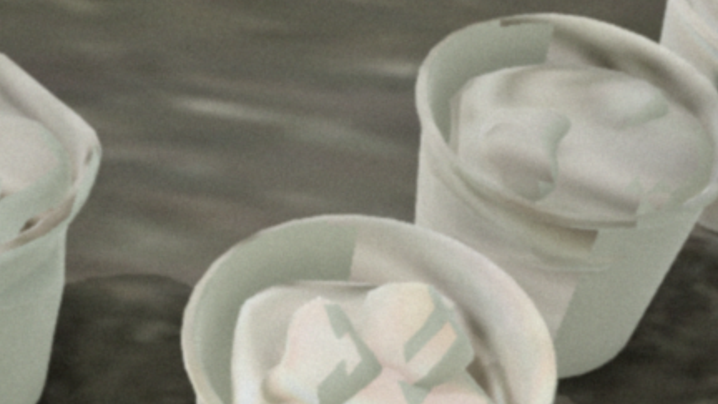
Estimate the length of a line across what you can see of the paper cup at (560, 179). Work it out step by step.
Physical size ≈ 5.6 cm
Opposite edges: (415, 86), (676, 254)
Size in pixels = √((676 − 415)² + (254 − 86)²) = 310 px
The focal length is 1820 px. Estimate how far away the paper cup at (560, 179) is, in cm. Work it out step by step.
Distance from the camera = focal length × physical size / size in pixels = 1820 × 5.6 / 310 = 32.9 cm
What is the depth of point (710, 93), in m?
0.34
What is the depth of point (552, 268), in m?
0.32
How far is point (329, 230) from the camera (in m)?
0.31
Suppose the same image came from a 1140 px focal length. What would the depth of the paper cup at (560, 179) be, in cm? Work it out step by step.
Distance from the camera = focal length × physical size / size in pixels = 1140 × 5.6 / 310 = 20.6 cm
